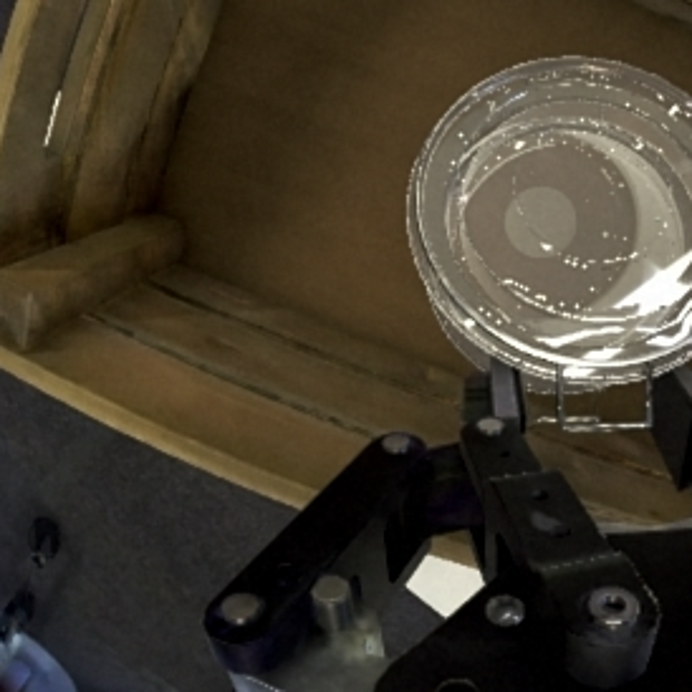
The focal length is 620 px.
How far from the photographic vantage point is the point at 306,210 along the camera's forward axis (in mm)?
295

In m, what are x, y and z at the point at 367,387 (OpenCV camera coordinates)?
(0.009, 0.018, 0.267)

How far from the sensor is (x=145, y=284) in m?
0.29

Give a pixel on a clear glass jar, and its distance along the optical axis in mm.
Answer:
[604, 263], 136 mm

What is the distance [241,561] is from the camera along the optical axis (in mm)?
1349

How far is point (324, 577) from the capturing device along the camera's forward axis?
8.8cm

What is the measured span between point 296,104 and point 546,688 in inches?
10.58

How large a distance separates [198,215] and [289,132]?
0.209 ft

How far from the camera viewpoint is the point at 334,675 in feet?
0.25

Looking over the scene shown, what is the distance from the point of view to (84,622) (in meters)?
1.57

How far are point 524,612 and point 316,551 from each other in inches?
1.28

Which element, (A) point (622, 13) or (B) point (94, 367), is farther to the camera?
(A) point (622, 13)

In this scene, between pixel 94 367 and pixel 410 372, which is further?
pixel 410 372

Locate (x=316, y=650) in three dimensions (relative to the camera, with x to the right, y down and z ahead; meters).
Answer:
(-0.006, 0.043, 0.082)

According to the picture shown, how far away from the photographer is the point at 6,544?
1.53m

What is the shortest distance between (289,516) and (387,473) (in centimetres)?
121.9

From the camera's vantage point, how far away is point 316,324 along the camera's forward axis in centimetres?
30.8
